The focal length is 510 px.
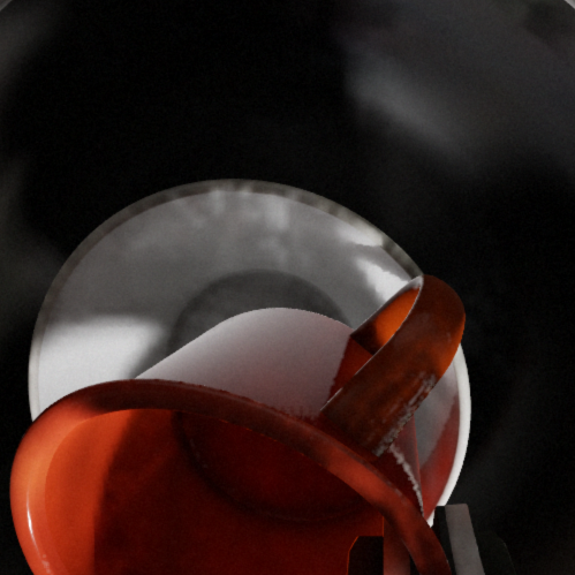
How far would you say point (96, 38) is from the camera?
0.488 ft

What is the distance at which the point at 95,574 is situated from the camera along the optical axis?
0.110 m

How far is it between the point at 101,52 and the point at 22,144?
0.044 meters

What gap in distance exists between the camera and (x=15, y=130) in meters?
0.157

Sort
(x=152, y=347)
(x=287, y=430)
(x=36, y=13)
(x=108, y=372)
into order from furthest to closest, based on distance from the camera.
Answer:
(x=152, y=347) > (x=108, y=372) > (x=36, y=13) > (x=287, y=430)

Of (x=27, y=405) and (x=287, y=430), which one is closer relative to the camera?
(x=287, y=430)

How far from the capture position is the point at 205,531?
0.151 m

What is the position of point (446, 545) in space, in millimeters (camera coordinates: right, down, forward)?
(27, 48, 83)

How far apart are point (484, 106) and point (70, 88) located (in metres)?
0.156

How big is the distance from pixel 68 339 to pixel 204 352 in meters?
0.069

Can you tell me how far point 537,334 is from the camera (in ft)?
0.655

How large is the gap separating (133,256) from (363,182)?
100 millimetres

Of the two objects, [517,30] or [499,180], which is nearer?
[517,30]

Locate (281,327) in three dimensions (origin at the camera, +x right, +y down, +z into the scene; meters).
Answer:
(-0.002, 0.010, 0.130)

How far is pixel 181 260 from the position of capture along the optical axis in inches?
7.13

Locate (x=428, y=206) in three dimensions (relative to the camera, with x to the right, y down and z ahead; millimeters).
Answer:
(58, -33, 206)

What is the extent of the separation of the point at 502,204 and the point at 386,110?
0.209 ft

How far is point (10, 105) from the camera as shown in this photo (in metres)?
0.146

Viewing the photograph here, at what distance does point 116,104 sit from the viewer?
192 millimetres

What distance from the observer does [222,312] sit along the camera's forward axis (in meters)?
0.208

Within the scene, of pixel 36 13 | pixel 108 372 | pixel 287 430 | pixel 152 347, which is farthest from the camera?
pixel 152 347

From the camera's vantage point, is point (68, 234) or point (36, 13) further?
point (68, 234)
